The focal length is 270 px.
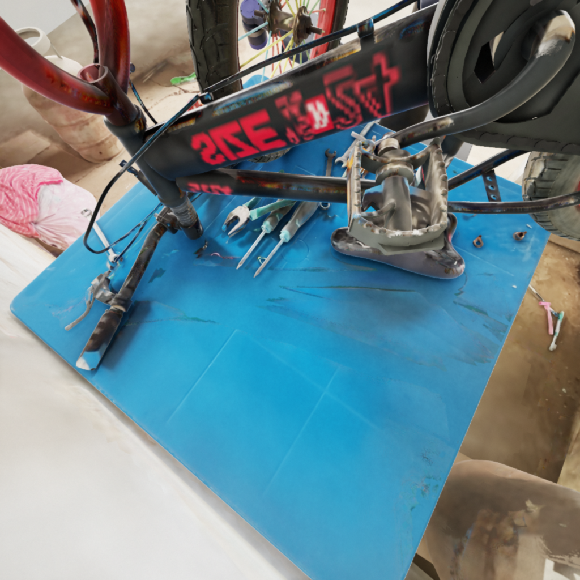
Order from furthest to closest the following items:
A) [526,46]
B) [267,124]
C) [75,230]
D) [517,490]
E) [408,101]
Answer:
[75,230] > [517,490] > [267,124] > [408,101] > [526,46]

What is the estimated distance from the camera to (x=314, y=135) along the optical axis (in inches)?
12.24

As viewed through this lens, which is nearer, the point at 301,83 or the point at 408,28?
the point at 408,28

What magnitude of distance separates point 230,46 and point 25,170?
1587 mm

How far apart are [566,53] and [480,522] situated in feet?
2.199

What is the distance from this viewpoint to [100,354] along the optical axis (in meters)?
0.472

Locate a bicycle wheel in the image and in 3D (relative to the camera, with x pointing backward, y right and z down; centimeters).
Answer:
(212, 62), at (-33.6, -9.5, -27.9)

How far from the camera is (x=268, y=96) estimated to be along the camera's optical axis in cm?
27.6

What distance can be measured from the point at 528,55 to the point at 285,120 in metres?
0.199

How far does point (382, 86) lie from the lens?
0.832 feet

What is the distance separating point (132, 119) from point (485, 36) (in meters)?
0.340

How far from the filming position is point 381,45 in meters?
0.232

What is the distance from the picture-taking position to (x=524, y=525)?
43.0 centimetres

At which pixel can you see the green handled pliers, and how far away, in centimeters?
(242,213), 55.5 centimeters

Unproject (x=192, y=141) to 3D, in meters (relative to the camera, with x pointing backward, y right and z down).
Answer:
(-0.330, -0.117, -0.178)

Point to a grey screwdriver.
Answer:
[299,218]

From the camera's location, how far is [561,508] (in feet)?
1.399

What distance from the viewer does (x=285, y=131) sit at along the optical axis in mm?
303

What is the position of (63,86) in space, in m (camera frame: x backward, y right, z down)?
(-0.248, -0.205, -0.184)

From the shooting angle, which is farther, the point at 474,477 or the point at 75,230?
the point at 75,230
